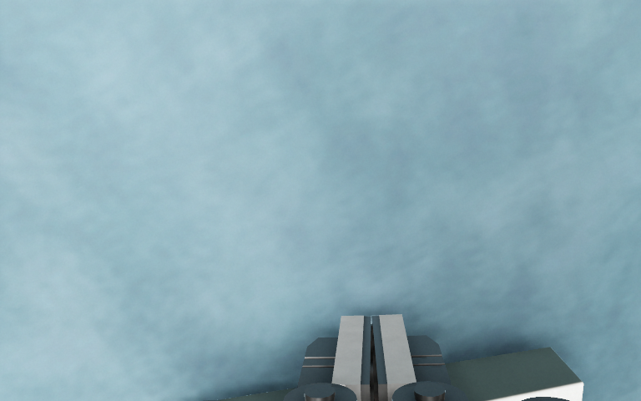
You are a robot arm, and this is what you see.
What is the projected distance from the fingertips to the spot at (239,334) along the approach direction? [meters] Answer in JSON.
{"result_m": 0.007}
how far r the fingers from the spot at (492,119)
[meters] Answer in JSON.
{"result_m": 0.059}
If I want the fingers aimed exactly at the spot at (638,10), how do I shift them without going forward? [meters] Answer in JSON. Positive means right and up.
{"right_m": 0.053, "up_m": 0.076}
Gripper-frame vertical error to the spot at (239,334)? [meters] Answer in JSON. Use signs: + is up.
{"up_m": 0.004}
